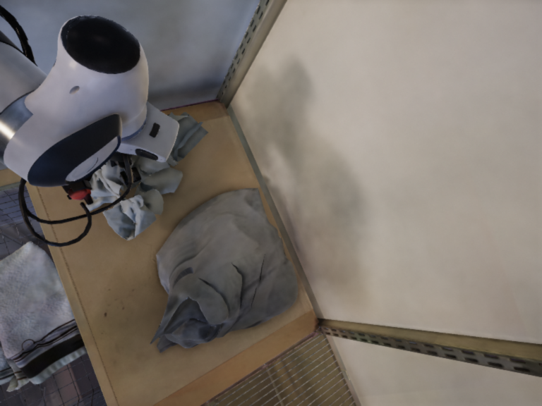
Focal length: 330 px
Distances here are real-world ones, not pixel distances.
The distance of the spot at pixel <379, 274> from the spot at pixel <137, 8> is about 23.1 in.
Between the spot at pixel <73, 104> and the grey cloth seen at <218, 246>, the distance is 15.0 in.
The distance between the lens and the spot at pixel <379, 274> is 23.1 in.
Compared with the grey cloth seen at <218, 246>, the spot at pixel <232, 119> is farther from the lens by 9.2 in.
